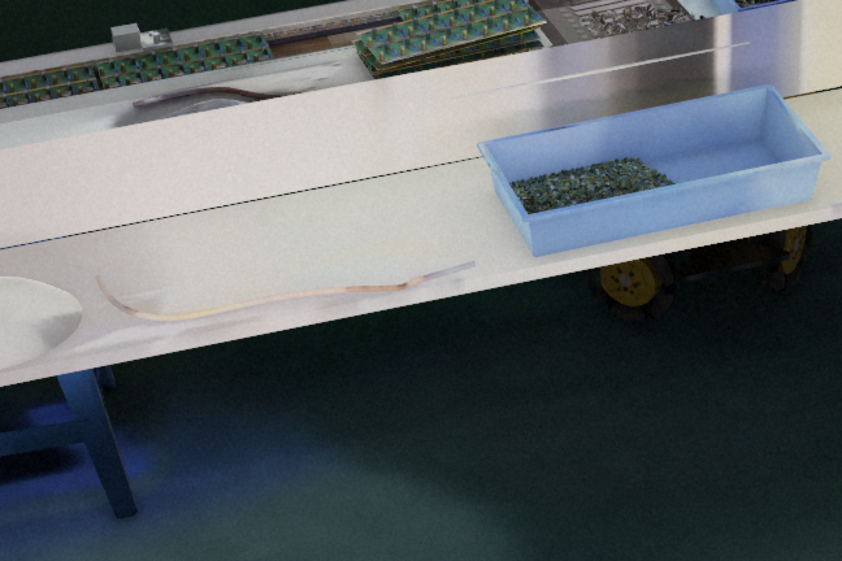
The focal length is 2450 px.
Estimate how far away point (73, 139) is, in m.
3.204
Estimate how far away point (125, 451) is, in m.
3.947
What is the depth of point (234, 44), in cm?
350.1
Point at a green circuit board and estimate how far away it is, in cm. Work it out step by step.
Pixel: (172, 57)
Edge pixels: (100, 75), (267, 44)
Span in pixels = sqrt((267 - 100)^2 + (75 - 44)^2) = 170 px
True span ≈ 24.2 cm
Distance = focal length * true span / span in pixels = 2450 * 24.2 / 170 = 348.8 cm
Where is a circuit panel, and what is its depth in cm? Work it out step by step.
Pixel: (404, 43)
Edge pixels: (369, 48), (532, 7)
Span in pixels = sqrt((532 - 369)^2 + (48 - 7)^2) = 168 px
True span ≈ 23.8 cm
Distance = focal length * true span / span in pixels = 2450 * 23.8 / 168 = 347.1 cm
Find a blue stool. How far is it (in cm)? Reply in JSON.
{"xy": [86, 386], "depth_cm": 369.9}
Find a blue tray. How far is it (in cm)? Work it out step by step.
Pixel: (714, 170)
Edge pixels: (500, 201), (816, 137)
Span in pixels = sqrt((816 - 500)^2 + (201 - 137)^2) = 322 px
True span ≈ 43.3 cm
Distance = focal length * true span / span in pixels = 2450 * 43.3 / 322 = 329.5 cm
